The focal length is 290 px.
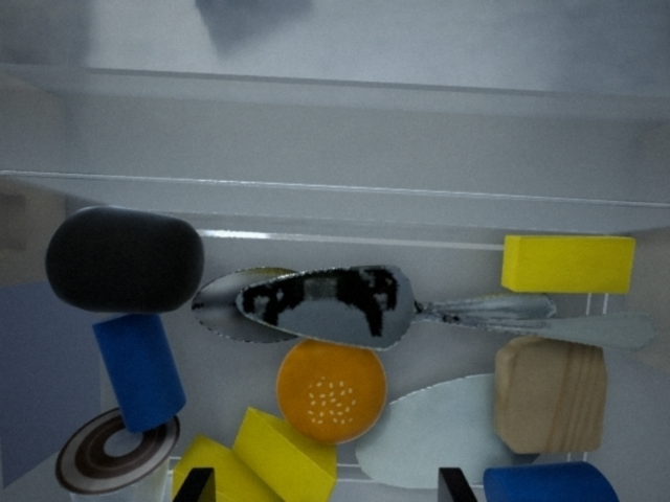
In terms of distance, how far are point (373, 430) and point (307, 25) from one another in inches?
9.19

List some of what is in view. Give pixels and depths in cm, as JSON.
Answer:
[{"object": "toy bun", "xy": [355, 387], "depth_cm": 15.0}, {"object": "cake server", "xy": [328, 303], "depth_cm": 14.9}, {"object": "blue cylinder", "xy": [140, 369], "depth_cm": 14.1}, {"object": "yellow block", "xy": [565, 264], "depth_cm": 14.8}]

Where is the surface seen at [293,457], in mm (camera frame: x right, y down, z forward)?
(-22, 111, 154)

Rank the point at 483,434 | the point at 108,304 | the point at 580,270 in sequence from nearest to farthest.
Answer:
the point at 108,304, the point at 580,270, the point at 483,434

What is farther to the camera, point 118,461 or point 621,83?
point 621,83

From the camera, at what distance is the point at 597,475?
0.510 feet

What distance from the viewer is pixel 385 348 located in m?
0.156

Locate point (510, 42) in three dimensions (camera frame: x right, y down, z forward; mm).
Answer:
(97, -116, 160)

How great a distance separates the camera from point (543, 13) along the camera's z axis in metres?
0.159

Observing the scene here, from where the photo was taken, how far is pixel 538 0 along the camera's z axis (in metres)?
0.158

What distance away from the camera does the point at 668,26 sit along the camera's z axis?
160mm

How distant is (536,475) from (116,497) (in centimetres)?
20.9

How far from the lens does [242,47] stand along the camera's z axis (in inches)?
6.30

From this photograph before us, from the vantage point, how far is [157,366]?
146 millimetres

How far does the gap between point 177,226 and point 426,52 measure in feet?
0.526

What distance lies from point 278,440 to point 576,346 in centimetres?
17.0

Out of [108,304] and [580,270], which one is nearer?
[108,304]

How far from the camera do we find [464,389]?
168mm
